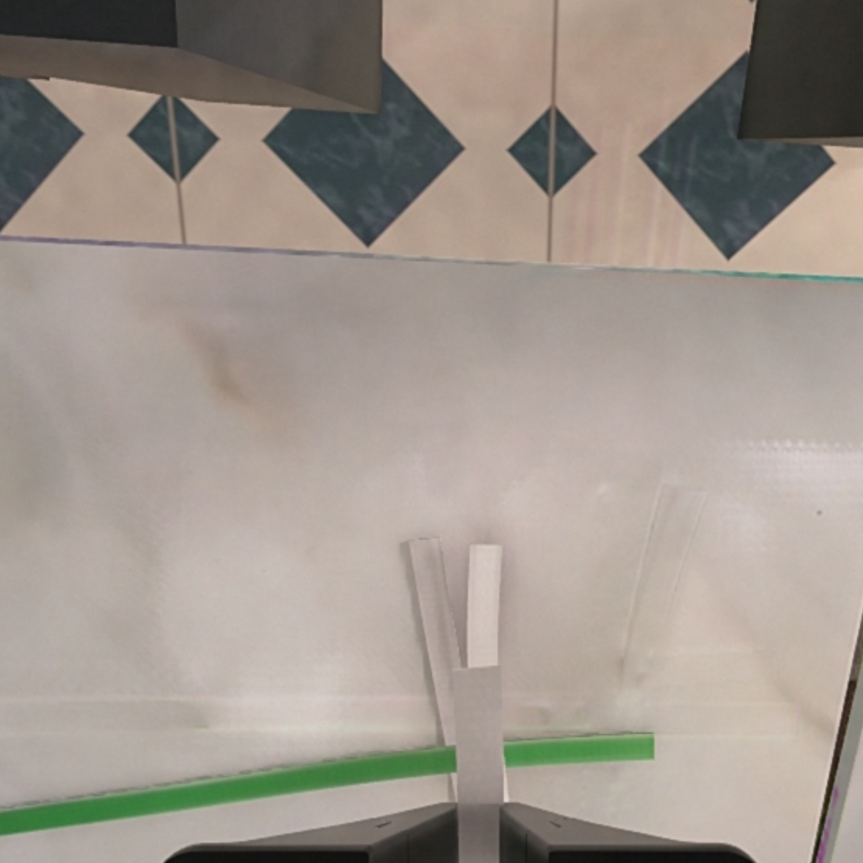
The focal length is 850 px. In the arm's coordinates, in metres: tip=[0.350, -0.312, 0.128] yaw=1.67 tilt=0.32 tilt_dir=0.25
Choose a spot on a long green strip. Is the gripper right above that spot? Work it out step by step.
Long green strip: at (145, 798)
Spot straight below the gripper: (480, 618)
Gap right in the image ~ -0.108 m
Gap up in the image ~ -0.067 m
Image right, in the arm's axes = (cos(yaw), sin(yaw)) = (cos(1.67), sin(1.67)) = (-0.099, 0.995)
Image up, in the arm's axes = (-sin(yaw), cos(yaw)) = (-0.995, -0.099)
Move = gap right * image right + gap up * image up = -0.108 * (-0.099, 0.995) + (-0.067) * (-0.995, -0.099) = (0.077, -0.101) m
Target = tip + move = (0.350, -0.312) + (0.077, -0.101) = (0.427, -0.413) m
Distance to move = sqrt(0.077**2 + (-0.101)**2) = 0.127 m
Lined up (within 0.02 m)? 0.127 >= 0.02, so no
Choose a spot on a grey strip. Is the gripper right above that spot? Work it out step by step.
Grey strip: at (436, 582)
Spot straight below the gripper: (480, 618)
Gap right in the image ~ -0.013 m
Gap up in the image ~ 0.009 m
Image right, in the arm's axes = (cos(yaw), sin(yaw)) = (cos(1.67), sin(1.67)) = (-0.099, 0.995)
Image up, in the arm's axes = (-sin(yaw), cos(yaw)) = (-0.995, -0.099)
Move = gap right * image right + gap up * image up = -0.013 * (-0.099, 0.995) + 0.009 * (-0.995, -0.099) = (-0.008, -0.014) m
Target = tip + move = (0.350, -0.312) + (-0.008, -0.014) = (0.342, -0.326) m
Distance to move = sqrt((-0.008)**2 + (-0.014)**2) = 0.016 m
Lined up (within 0.02 m)? 0.016 < 0.02, so yes
